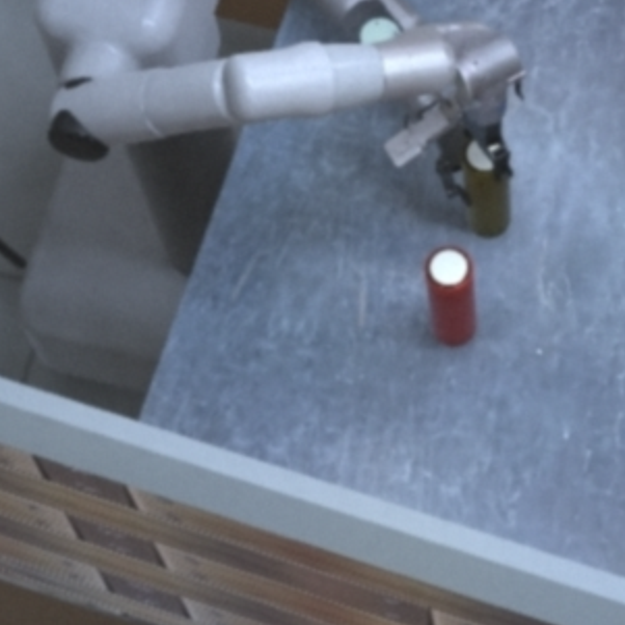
(1) Which has the larger depth value, the spot at pixel (104,389) or the olive-yellow thermos near (497,200)?
Solution: It's the spot at pixel (104,389).
(2) Along the viewing direction, how far away is the spot at pixel (84,36)?
Solution: Estimated at 3.28 m.
(3) From the viewpoint of this shot, is the red thermos bottle near (447,316) under 2 m away? Answer yes or no.
Solution: No.
(4) Estimate how far the spot at pixel (374,71) lies from the olive-yellow thermos near (497,200) in the physical scene.
Solution: Close to 0.47 m.
(5) Is it the spot at pixel (169,246) or the spot at pixel (374,71) that's closer to the camera?
Solution: The spot at pixel (374,71).
(6) Give an estimate of the distance between the red thermos bottle near (447,316) and the spot at pixel (169,246).
Solution: Around 0.75 m.
(7) Determine whether the spot at pixel (69,260) is located at a distance greater than 9.7 m from the camera. Answer yes or no.
Solution: No.
(8) How much distance lies between the spot at pixel (104,389) and the spot at pixel (84,36), point to point?
Solution: They're about 1.23 m apart.
